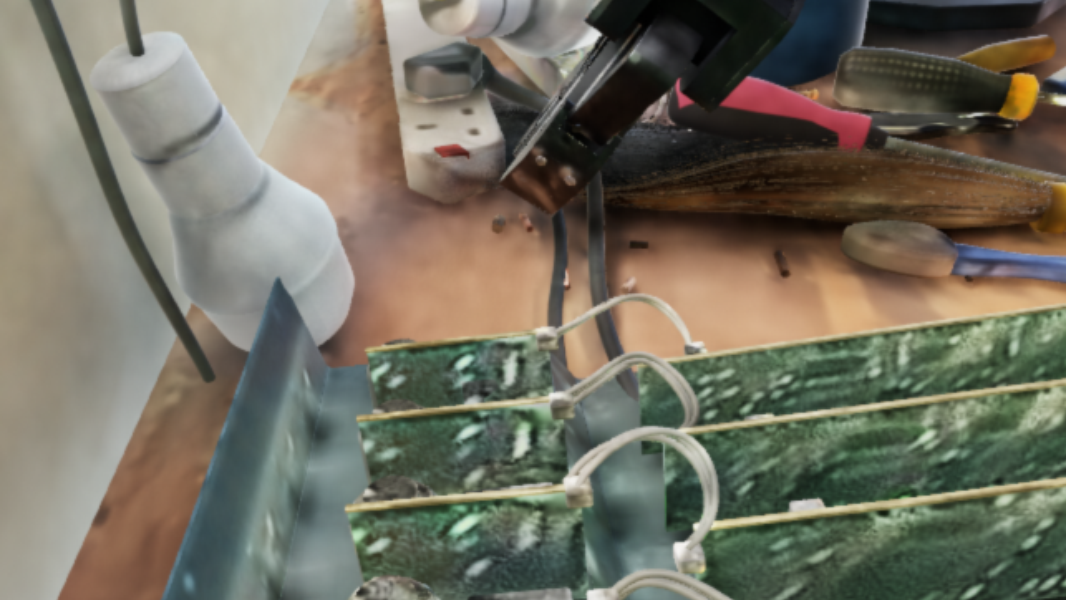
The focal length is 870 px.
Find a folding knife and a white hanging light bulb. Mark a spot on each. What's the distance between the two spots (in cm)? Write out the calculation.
Folding knife: pixel (924, 125), depth: about 44.4 cm
White hanging light bulb: pixel (211, 203), depth: about 28.8 cm
Gap in the image plane: about 32.2 cm
Depth gap = 44.4 - 28.8 = 15.6 cm
Distance = sqrt(gap in the image plane^2 + depth gap^2) = sqrt(32.2^2 + 15.6^2) = 35.8 cm
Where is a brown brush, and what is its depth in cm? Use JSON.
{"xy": [892, 191], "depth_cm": 36.5}
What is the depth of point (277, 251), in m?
0.302
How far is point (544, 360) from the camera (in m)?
0.260
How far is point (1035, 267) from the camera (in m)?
0.347
